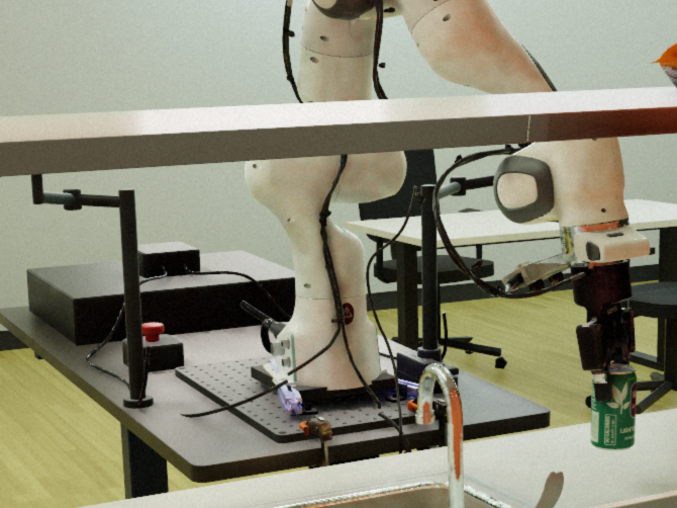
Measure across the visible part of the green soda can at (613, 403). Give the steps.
Physical span: about 11.6 cm
Edges: (612, 451), (614, 363)
Span in pixels = sqrt((614 - 612)^2 + (451 - 363)^2) = 88 px
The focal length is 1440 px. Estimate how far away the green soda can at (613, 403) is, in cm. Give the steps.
Distance from the camera = focal length * physical span / span in pixels = 1440 * 11.6 / 88 = 189.8 cm
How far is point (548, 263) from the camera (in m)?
1.82
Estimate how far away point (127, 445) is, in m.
3.10
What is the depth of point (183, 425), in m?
2.19
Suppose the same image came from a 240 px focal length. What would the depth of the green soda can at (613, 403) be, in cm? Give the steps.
Distance from the camera = focal length * physical span / span in pixels = 240 * 11.6 / 88 = 31.6 cm
